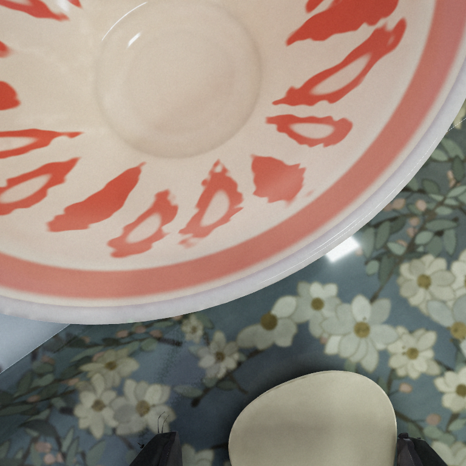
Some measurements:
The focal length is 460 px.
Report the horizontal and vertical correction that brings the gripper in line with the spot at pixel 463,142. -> 4.5 centimetres to the right and 5.0 centimetres up.
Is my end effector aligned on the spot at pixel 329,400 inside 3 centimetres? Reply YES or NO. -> YES.
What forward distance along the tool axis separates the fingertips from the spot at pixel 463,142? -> 5.7 centimetres.
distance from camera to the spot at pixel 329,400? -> 9.8 centimetres.
